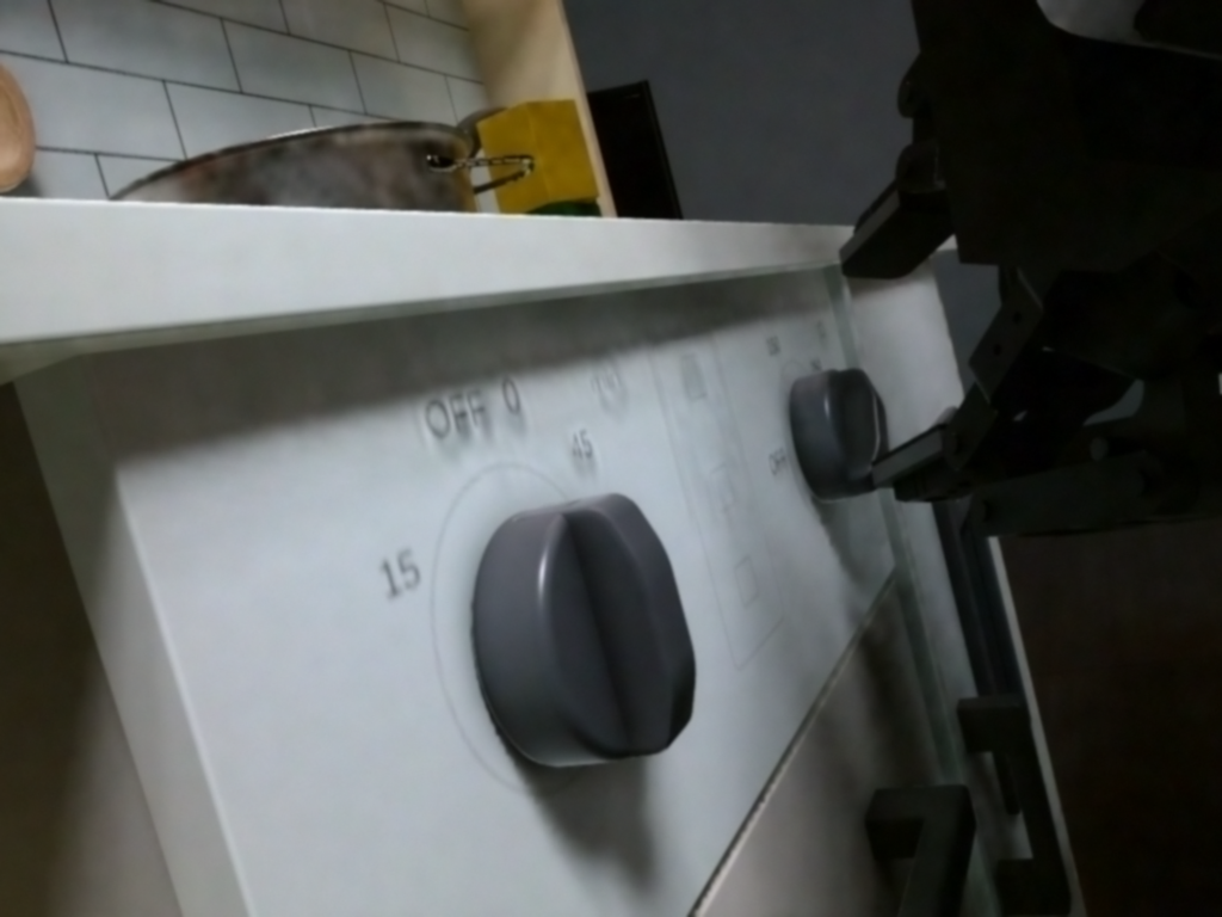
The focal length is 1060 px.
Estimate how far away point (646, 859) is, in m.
0.182
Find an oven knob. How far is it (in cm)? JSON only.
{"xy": [827, 450], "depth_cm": 30.3}
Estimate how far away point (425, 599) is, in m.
0.142
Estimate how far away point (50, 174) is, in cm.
41.2
